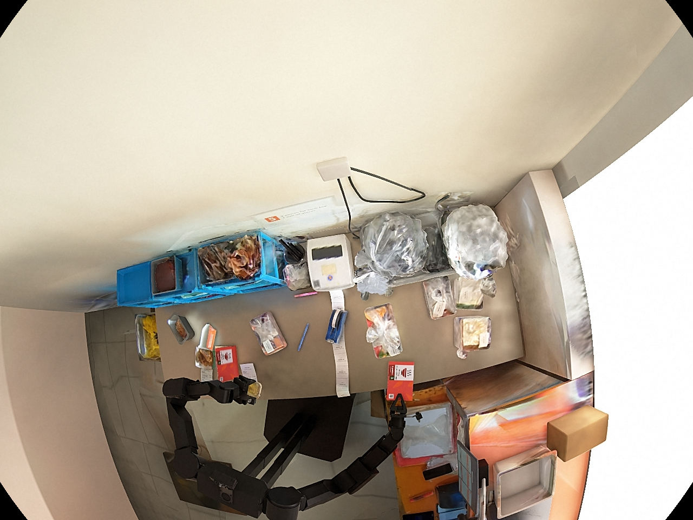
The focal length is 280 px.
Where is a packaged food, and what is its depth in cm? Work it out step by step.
Location: (436, 303)
Endpoints: (434, 277), (443, 317)
Size in the image = √((443 - 434)² + (317 - 277)²) = 41 px
Real size ≈ 17.2 cm
Distance = focal length · real size / size in the image = 280 · 17.2 / 41 = 117.5 cm
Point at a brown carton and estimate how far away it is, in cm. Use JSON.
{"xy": [586, 429], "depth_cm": 57.0}
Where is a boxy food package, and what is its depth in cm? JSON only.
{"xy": [470, 339], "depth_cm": 102.7}
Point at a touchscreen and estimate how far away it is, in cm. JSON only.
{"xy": [467, 461], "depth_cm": 71.2}
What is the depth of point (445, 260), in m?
1.155
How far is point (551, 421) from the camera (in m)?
0.706
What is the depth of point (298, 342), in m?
1.284
